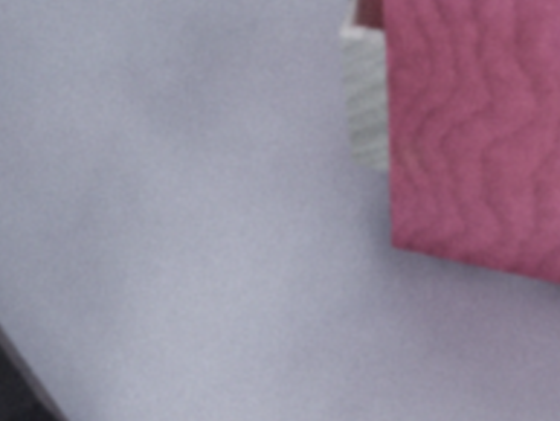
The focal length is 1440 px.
Looking at this photo, is pixel (x=216, y=45) or pixel (x=393, y=164) farther from where the picture was taken? Answer in a sentence. Answer: My answer is pixel (x=216, y=45).
Can you tell how far pixel (x=65, y=361) is from the camera? In inches, please. Answer in a sentence. Answer: It's about 13.3 inches away.
I want to know how far pixel (x=198, y=82) is from the camera. In inches, please. Tell me briefly. Answer: Depth: 14.3 inches.
How far is it from pixel (x=198, y=387) over to pixel (x=65, y=361)? In inches, please. Tell me briefly. Answer: Approximately 1.3 inches.
What's the camera's distance to pixel (x=515, y=248)? In inches, please. Answer in a sentence. Answer: It's roughly 12.6 inches from the lens.
Need depth of pixel (x=76, y=210) from the camera. In inches, please. Tell me briefly. Answer: 13.9 inches, roughly.
Could you estimate how far pixel (x=198, y=387) is from the camera? In inches, please. Answer in a sentence. Answer: That's 13.1 inches.
Measure pixel (x=393, y=164) to pixel (x=216, y=45), straight line. In inches, please. Tell me briefly. Answer: Roughly 3.4 inches in a straight line.
